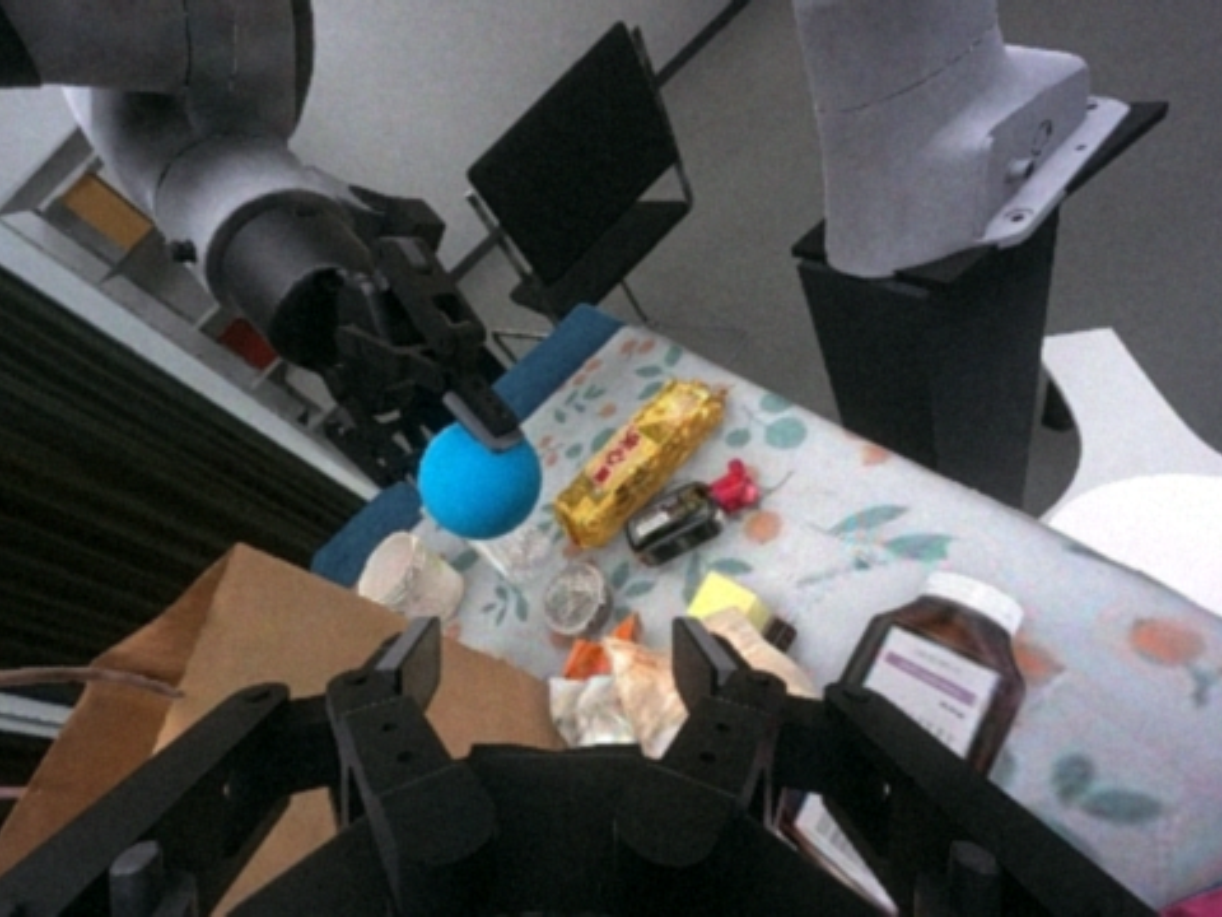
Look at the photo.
Operator: For a two-finger grasp, how wide is the gold snack package at pixel (602, 495)? [cm] Leave out the unit.
Robot: 6.4
Operator: closer to camera: the dark bottle at pixel (655, 546) or the blue ball?
Robot: blue ball
Operator: how long is the gold snack package at pixel (602, 495) actually, not in the image
[cm] Leave out the unit.
Robot: 19.5
Operator: 8cm: is the blue ball wider than that? Yes or no?
Robot: no
Operator: Determine the distance from the blue ball at pixel (469, 485) to the gold snack package at pixel (602, 495). [cm] Leave out the unit.
Robot: 21.7
